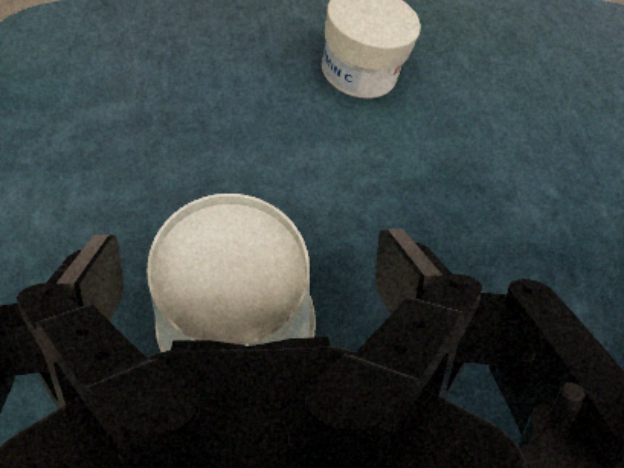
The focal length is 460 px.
How far left/right must the TCP travel to sit in line with the white container seen at [344, 75]? (in cm)
5.7 cm right
where's the spot at pixel [270, 235] from the tool tip, lateral vertical and depth
(in cm)
0.8 cm right / 0.3 cm up / 0.9 cm forward
How far in front of the end effector tip, along its axis, is the spot at pixel [260, 247]? (in cm)
0.5 cm
Need the left-right offset of the spot at pixel [279, 230] wrt the fingertips. (in cm)
1.1 cm right
Teleop question: on the wrist feed, do I drive up or down to aim at the white container seen at [344, 75]?
up
how much up/down does the arm need to go, in the gripper's own frame, to face the spot at pixel [279, 230] straight on
(in cm)
0.4 cm up
